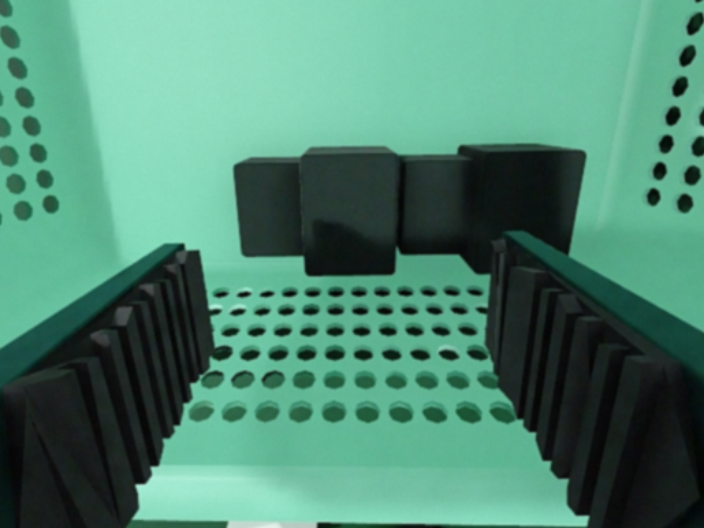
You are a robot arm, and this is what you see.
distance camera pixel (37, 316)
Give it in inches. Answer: 5.8 in.
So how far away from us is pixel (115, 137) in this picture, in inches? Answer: 6.7 in.
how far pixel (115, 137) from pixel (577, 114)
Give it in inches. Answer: 7.8 in.
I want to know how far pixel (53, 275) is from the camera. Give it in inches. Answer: 6.3 in.
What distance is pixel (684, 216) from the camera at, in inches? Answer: 6.1 in.
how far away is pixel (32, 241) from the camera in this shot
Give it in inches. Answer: 6.1 in.
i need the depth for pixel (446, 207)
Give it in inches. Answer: 6.2 in.
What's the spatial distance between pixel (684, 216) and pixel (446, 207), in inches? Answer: 3.4 in.
